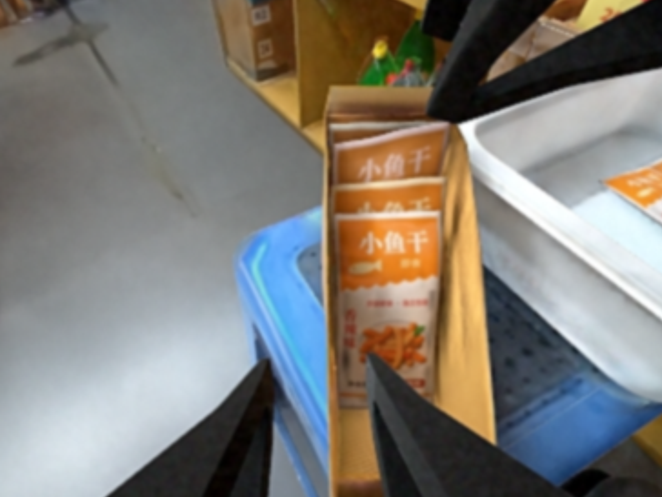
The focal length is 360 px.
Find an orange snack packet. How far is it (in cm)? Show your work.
Location: (402, 157)
Edge pixels: (332, 164), (447, 148)
Size in the image = √((447 − 332)² + (164 − 148)²) = 116 px
True size ≈ 6.3 cm
Depth = focal length × true size / size in the image = 360 × 6.3 / 116 = 19.6 cm
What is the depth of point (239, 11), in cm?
112.6
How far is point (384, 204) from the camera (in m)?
0.203
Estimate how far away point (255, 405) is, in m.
0.087
